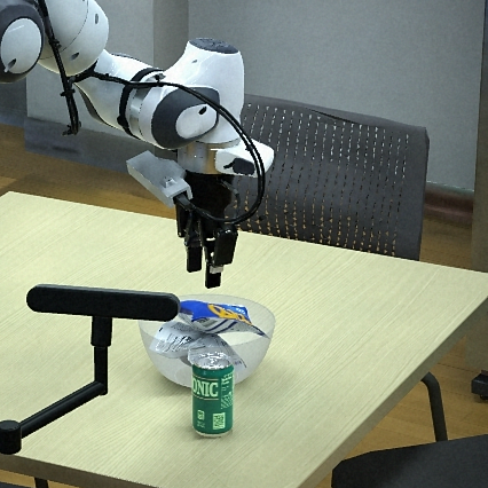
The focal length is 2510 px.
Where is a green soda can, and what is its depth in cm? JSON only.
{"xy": [211, 410], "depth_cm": 344.0}
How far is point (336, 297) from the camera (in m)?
3.927
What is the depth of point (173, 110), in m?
3.340
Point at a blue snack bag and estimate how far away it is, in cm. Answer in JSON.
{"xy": [228, 314], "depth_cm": 359.9}
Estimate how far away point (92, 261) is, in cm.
407.6
